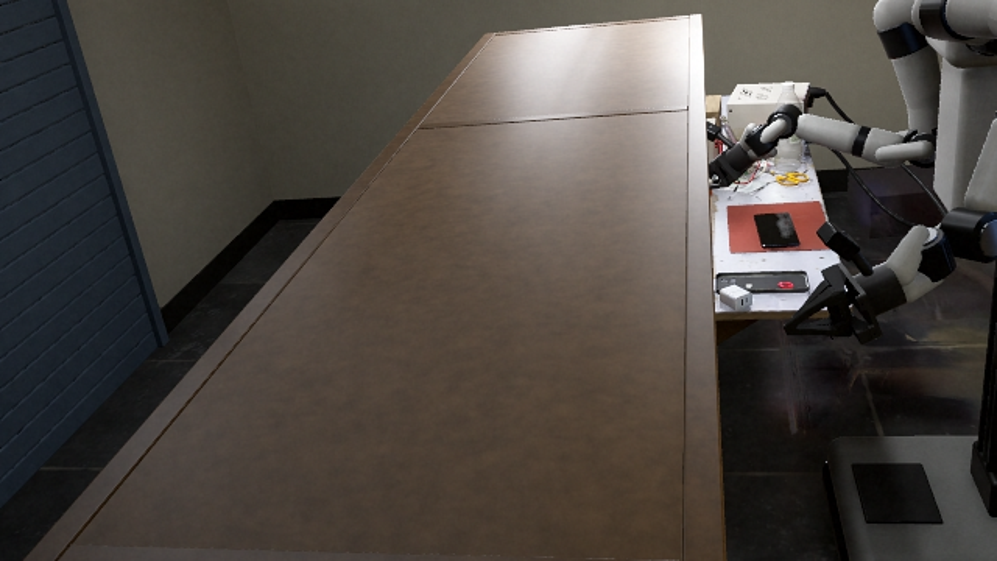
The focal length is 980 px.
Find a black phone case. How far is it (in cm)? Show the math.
Location: (798, 276)
Endpoints: (715, 284), (808, 281)
Apparent span = √((808 - 715)² + (284 - 281)²) = 93 px
Actual span ≈ 17.5 cm
Depth = focal length × actual span / apparent span = 980 × 17.5 / 93 = 184.4 cm
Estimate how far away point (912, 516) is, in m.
2.001
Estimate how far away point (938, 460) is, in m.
2.163
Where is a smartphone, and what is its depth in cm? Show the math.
Location: (775, 231)
Endpoints: (757, 231), (795, 229)
Apparent span = √((795 - 757)² + (231 - 229)²) = 38 px
Actual span ≈ 8.0 cm
Depth = focal length × actual span / apparent span = 980 × 8.0 / 38 = 206.3 cm
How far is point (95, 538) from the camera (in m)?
0.728
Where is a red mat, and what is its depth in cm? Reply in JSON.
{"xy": [745, 236], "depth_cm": 210.2}
